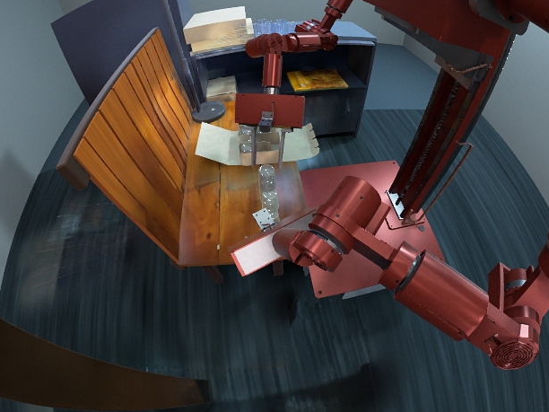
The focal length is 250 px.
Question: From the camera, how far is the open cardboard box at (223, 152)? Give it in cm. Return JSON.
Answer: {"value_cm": 93.1}

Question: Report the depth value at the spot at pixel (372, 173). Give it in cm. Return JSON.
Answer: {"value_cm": 109.1}

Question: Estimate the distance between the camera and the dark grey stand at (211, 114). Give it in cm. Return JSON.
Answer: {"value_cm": 108.3}

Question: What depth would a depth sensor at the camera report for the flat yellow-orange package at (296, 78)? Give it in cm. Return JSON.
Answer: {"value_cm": 127.8}

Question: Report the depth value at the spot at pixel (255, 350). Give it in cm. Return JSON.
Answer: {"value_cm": 92.8}

